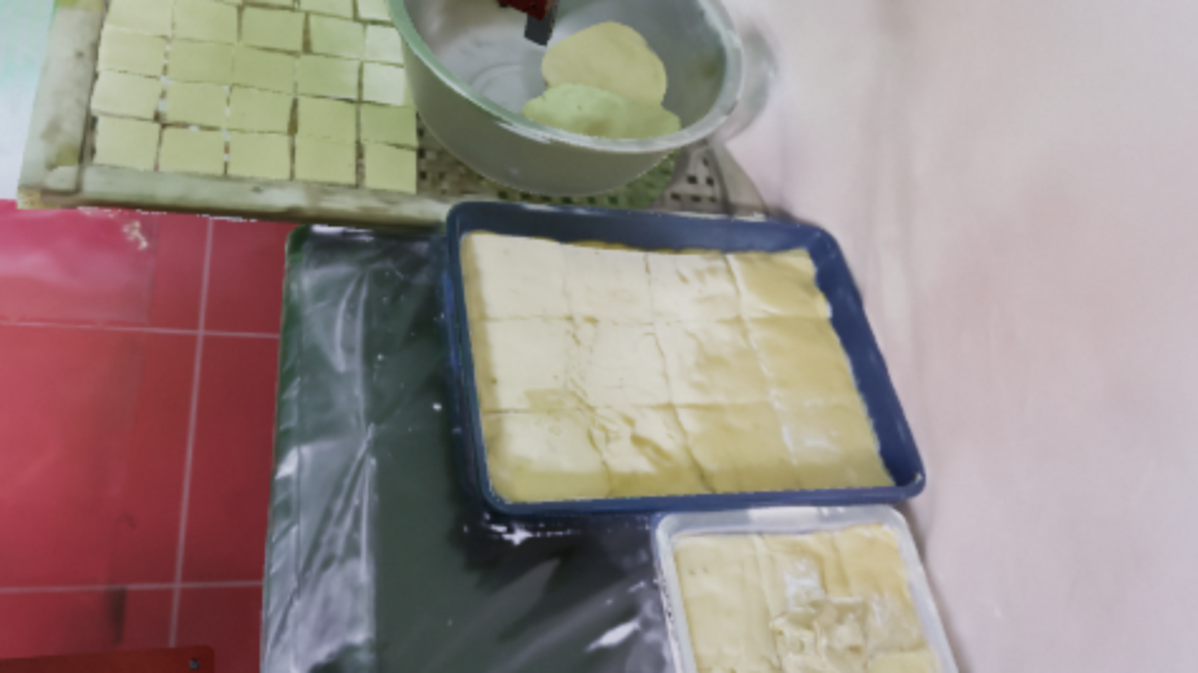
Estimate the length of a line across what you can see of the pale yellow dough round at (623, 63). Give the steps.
Actual span ≈ 10.7 cm
Edges: (549, 49), (665, 71)
Apparent span = √((665 - 549)² + (71 - 49)²) = 118 px
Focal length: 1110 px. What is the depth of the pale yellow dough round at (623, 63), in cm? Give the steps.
Depth = focal length × actual span / apparent span = 1110 × 10.7 / 118 = 100.7 cm
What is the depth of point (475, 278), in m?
0.820
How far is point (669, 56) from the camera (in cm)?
98.8
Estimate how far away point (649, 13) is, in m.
0.994
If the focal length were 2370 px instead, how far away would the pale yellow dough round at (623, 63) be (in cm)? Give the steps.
Depth = focal length × actual span / apparent span = 2370 × 10.7 / 118 = 214.9 cm
